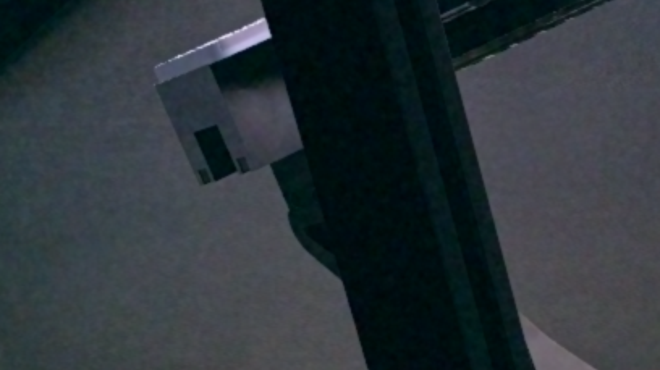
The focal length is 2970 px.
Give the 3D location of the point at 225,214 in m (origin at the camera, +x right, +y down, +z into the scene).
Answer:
(-0.031, 0.009, 0.893)

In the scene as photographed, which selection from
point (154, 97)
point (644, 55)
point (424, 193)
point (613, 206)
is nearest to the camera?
point (424, 193)

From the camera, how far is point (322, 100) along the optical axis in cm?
46.5

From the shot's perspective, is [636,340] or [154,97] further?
[154,97]

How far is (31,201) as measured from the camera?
939 millimetres

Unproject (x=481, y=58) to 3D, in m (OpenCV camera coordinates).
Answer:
(0.030, -0.025, 0.592)

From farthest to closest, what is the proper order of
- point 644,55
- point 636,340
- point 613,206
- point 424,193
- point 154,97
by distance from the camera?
point 154,97
point 644,55
point 613,206
point 636,340
point 424,193

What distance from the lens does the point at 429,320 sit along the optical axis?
0.477 metres

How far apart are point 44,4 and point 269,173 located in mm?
219

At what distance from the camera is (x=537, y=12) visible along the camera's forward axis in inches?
23.38

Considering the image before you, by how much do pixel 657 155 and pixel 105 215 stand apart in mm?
175

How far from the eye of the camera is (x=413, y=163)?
0.463 meters

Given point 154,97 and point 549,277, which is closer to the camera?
point 549,277

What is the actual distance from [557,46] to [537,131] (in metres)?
0.062

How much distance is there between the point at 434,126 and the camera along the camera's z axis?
0.476 m

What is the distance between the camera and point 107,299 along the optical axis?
0.861 m

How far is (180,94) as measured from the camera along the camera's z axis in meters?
0.589

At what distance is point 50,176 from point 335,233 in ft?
1.587

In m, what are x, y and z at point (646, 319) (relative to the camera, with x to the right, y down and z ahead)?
(0.082, 0.035, 0.769)

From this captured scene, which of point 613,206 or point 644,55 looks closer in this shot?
point 613,206

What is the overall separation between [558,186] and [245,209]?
100 mm

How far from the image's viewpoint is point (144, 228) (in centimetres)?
89.9

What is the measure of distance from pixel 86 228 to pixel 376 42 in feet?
1.520
